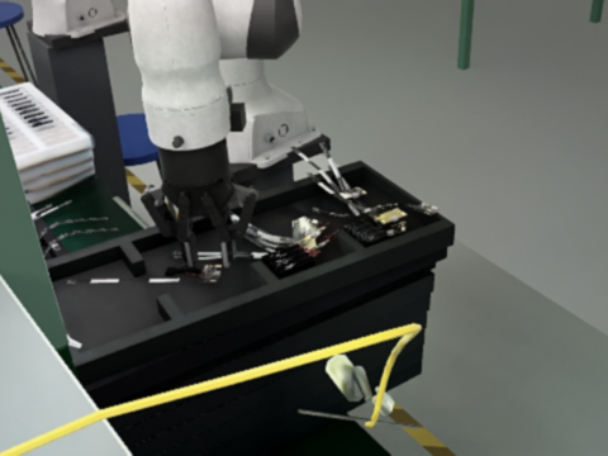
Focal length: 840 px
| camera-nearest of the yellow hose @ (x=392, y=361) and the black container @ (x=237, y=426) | the yellow hose |
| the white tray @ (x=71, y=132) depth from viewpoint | 1668 mm |
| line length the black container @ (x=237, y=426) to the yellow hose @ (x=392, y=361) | 426 mm |
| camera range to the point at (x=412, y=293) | 1093 mm |
